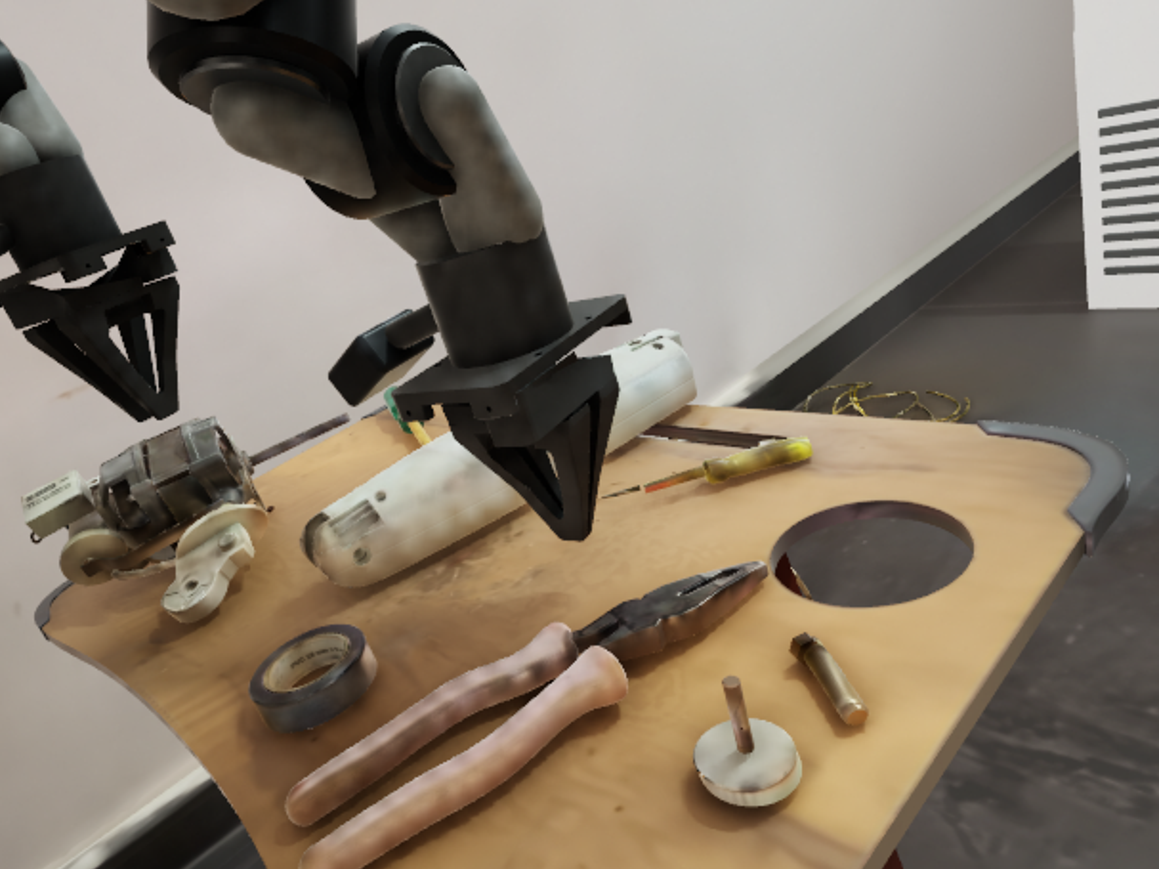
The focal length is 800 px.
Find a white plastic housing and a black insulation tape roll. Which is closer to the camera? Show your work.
White plastic housing: at (380, 516), depth: about 44.9 cm
Black insulation tape roll: at (275, 699), depth: about 35.8 cm
Comparison: 35.8 < 44.9
Answer: black insulation tape roll
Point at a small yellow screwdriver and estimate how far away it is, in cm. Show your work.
Pixel: (787, 453)
Edge pixels: (643, 488), (809, 443)
Apparent size = sqrt((809 - 643)^2 + (488 - 443)^2) = 172 px
Real size: about 9.1 cm
Distance from the camera = focal length * real size / apparent size = 800 * 9.1 / 172 = 42.3 cm
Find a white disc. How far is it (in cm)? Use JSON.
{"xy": [739, 753], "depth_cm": 25.9}
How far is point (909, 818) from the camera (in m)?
0.239
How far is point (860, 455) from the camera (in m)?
0.422
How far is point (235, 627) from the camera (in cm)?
47.3
